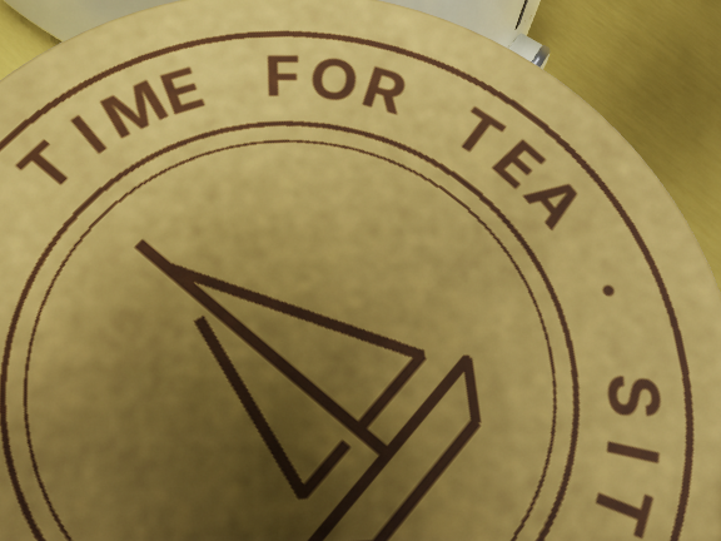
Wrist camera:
How far from the spot at pixel (x=660, y=400) is the spot at pixel (x=214, y=352) (m)? Roughly is fine.
0.05
What is the depth value of the spot at pixel (x=699, y=314) (m)? Roughly is fine.
0.11
From where this photo was taken, how far away is the spot at pixel (x=234, y=328) (m)? Roughly is fine.
0.10
Please estimate how far the spot at pixel (x=371, y=1) lies from the spot at pixel (x=61, y=160). Report lengths in m. Roughly is fine.
0.04
Which has more distance from the camera: the spot at pixel (x=371, y=1) or the spot at pixel (x=446, y=14)?
spot at pixel (x=446, y=14)
Estimate the camera's range to the spot at pixel (x=660, y=400). Report lengths in m. Roughly is fine.
0.10
So how far away from us is the spot at pixel (x=61, y=160) in this picture (m)? Roughly is fine.
0.11
